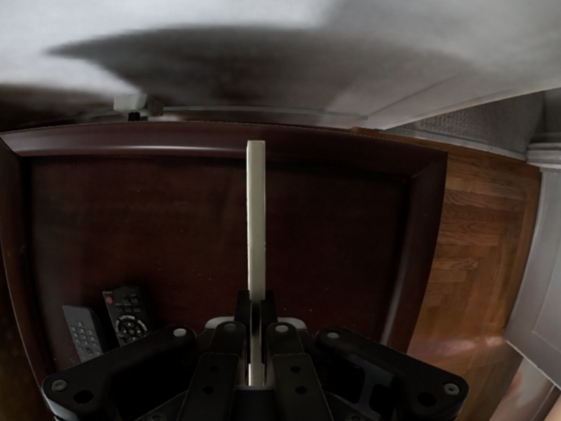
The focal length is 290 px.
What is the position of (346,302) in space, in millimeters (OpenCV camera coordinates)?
(72, 98, 296)

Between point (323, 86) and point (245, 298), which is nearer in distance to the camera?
point (245, 298)

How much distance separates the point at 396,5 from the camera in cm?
19.4

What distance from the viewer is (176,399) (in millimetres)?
63

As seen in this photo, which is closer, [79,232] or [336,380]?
[336,380]

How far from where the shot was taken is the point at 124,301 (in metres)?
0.260

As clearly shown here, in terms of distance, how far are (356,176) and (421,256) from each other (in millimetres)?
104

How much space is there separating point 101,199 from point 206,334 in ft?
0.781

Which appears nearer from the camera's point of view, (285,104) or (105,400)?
(105,400)

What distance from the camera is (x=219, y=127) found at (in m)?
0.238

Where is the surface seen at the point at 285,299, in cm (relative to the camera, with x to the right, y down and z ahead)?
(0.6, 9.3, 29.2)

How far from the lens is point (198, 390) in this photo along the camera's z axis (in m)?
0.061

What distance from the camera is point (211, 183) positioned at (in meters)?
0.271

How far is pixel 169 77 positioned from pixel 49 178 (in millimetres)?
273

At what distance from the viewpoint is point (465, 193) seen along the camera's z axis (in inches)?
37.93

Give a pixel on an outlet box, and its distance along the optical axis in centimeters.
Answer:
[149,109], 54.9 centimeters

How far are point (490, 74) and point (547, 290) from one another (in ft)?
3.875

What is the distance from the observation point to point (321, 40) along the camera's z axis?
0.292m
